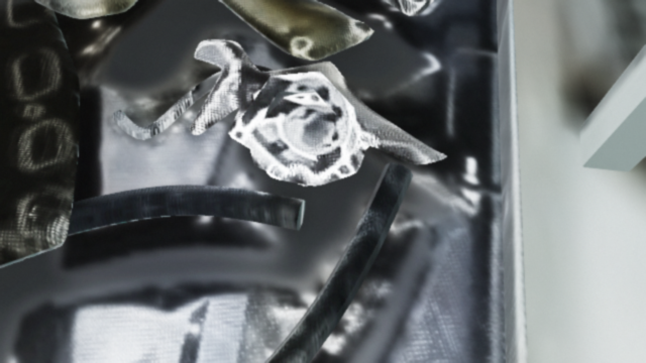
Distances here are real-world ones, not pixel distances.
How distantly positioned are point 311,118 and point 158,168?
0.13m

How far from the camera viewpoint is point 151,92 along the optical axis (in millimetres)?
475

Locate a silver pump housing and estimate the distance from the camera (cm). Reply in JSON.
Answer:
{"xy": [306, 117], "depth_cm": 43.3}

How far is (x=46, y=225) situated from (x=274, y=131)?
0.17 metres

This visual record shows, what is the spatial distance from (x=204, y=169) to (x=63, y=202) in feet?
0.35

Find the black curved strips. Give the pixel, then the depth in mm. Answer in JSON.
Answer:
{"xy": [254, 203], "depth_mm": 401}

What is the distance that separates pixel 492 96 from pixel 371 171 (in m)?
0.12

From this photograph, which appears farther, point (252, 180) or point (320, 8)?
point (320, 8)

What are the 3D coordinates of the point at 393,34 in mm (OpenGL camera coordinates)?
(61, 129, -493)

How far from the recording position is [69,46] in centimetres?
49.6

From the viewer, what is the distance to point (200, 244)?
0.42 metres

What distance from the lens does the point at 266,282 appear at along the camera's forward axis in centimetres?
40.5

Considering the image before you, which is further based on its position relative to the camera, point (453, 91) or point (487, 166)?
point (453, 91)

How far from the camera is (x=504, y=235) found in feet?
1.35

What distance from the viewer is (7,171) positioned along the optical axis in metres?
0.38

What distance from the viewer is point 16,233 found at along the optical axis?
1.180 feet

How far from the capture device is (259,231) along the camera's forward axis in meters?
0.42

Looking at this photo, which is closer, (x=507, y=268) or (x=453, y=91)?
(x=507, y=268)

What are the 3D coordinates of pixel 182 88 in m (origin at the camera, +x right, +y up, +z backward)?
(-0.119, 0.079, -0.476)
